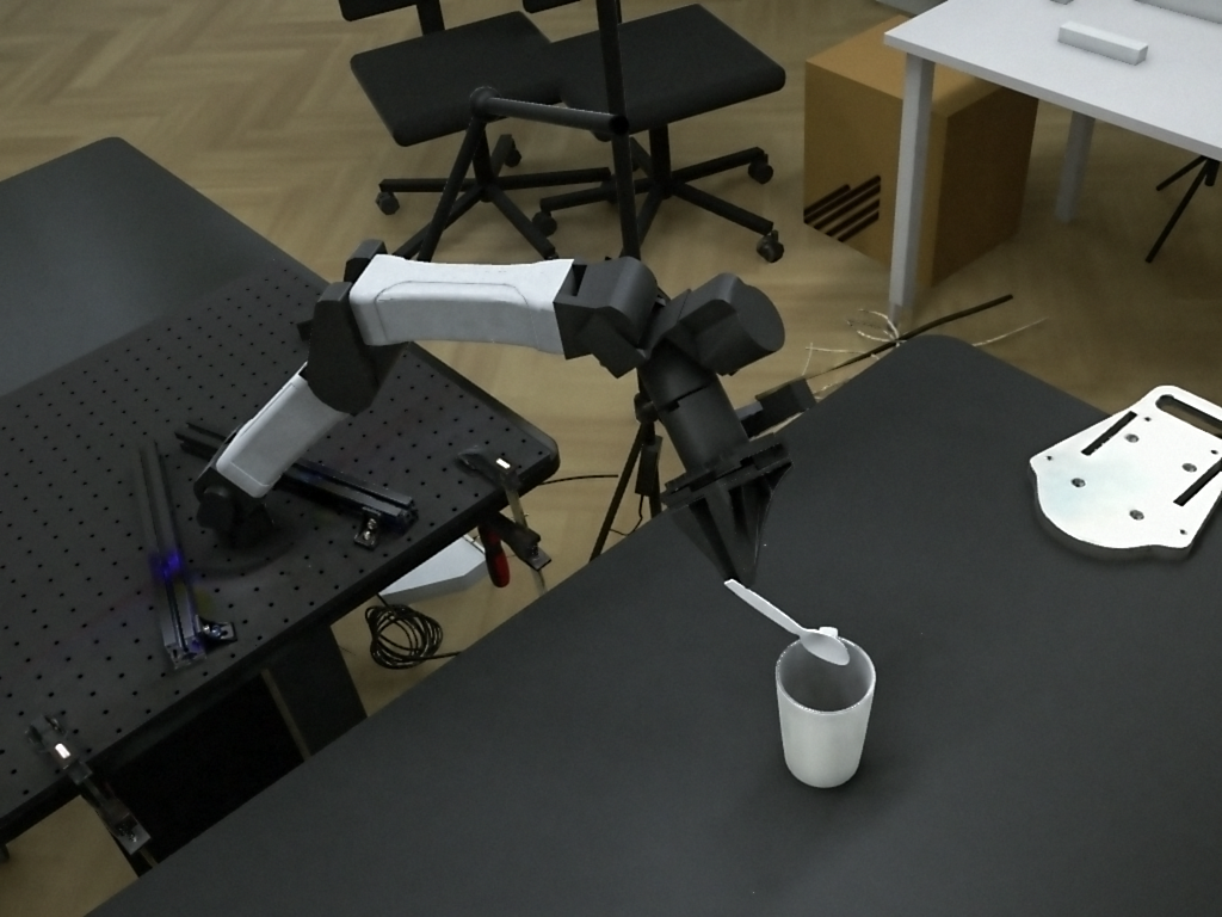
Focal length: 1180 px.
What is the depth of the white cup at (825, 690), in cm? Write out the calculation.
True size ≈ 14.5 cm
Endpoints: (825, 627), (825, 787)
Apparent size = 787 - 627 = 160 px
Distance = focal length × true size / apparent size = 1180 × 14.5 / 160 = 106.9 cm
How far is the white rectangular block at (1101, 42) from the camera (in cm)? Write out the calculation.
True size ≈ 16.3 cm
Endpoints: (1059, 30), (1146, 56)
Apparent size = √((1146 - 1059)² + (56 - 30)²) = 91 px
Distance = focal length × true size / apparent size = 1180 × 16.3 / 91 = 211.4 cm
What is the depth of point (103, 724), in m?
1.11
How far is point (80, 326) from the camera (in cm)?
163.5
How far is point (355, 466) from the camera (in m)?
1.34
